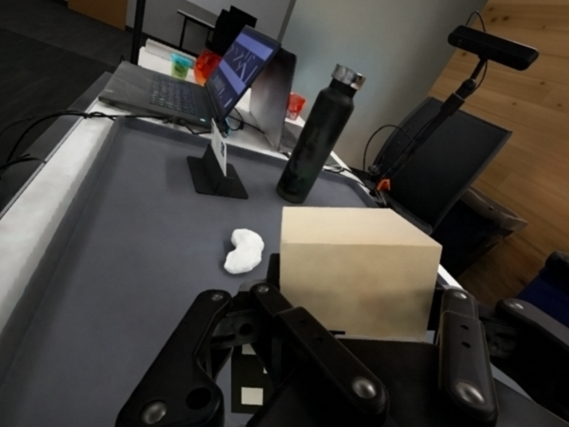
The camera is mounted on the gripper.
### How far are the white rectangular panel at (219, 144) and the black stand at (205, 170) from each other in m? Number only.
0.082

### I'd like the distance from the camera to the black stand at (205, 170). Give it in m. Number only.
0.533

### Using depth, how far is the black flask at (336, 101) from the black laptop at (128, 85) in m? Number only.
0.568

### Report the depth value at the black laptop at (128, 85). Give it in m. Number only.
0.703

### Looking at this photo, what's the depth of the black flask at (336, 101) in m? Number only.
0.467

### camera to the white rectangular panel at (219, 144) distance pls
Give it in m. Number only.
0.473

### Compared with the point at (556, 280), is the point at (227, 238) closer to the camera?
Yep.

